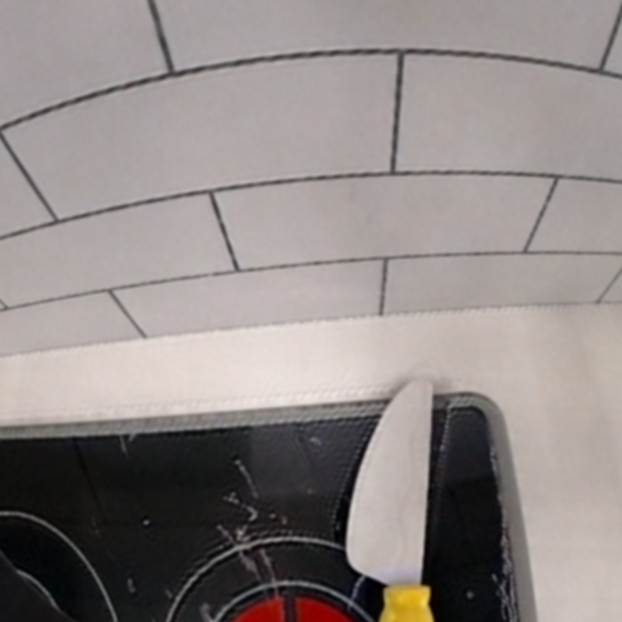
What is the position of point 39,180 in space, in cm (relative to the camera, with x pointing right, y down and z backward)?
(-7.6, -3.8, -10.9)

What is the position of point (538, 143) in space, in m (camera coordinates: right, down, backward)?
(0.059, -0.047, -0.107)

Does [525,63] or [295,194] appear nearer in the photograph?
[525,63]

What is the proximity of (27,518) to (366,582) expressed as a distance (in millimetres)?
133

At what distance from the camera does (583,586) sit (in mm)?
116

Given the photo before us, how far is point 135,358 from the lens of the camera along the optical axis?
18.1 cm

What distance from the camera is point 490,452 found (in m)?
0.143

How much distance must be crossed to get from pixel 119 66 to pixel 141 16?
13 millimetres

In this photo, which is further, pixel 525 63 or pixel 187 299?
pixel 187 299

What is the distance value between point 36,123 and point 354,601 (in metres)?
0.163

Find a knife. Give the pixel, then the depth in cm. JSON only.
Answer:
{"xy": [387, 470], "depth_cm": 13.9}

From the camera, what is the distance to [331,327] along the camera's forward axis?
0.179m

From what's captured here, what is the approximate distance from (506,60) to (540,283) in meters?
0.101

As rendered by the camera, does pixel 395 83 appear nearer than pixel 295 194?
Yes

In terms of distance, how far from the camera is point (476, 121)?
0.103m

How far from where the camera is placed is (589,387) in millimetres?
155

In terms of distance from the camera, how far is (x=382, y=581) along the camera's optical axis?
118 millimetres

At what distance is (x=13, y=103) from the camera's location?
0.087 meters
